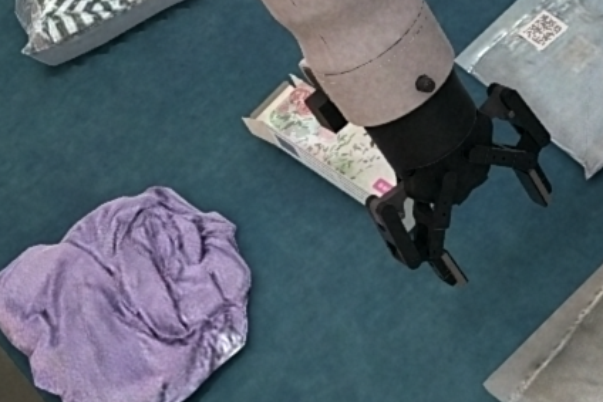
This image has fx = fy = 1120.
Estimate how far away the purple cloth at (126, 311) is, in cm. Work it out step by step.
Physical span ≈ 22.1 cm
Edges: (31, 372), (235, 243)
Apparent span = √((235 - 31)² + (372 - 243)²) = 241 px
Depth = focal length · physical span / apparent span = 1120 · 22.1 / 241 = 102.7 cm
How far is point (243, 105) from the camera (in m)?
1.172
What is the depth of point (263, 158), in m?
1.131
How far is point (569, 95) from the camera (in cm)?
105.9
